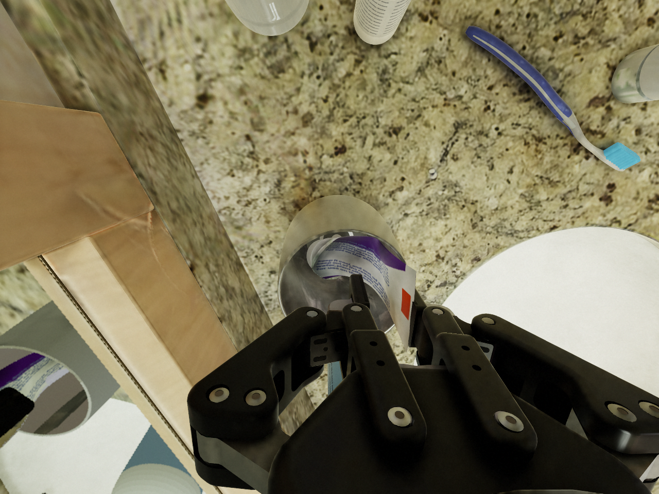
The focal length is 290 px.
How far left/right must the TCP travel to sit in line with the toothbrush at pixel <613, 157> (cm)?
right by 20.9 centimetres

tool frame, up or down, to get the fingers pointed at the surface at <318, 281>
down

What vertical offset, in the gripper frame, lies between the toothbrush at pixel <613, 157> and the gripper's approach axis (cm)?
up by 7.4 centimetres

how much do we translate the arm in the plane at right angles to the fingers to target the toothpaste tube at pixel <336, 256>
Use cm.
left by 2.3 centimetres, up by 0.5 centimetres

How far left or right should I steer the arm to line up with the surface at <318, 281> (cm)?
left by 3.7 centimetres

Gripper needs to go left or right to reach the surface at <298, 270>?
left

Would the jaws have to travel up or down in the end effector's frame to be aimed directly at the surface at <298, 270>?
down

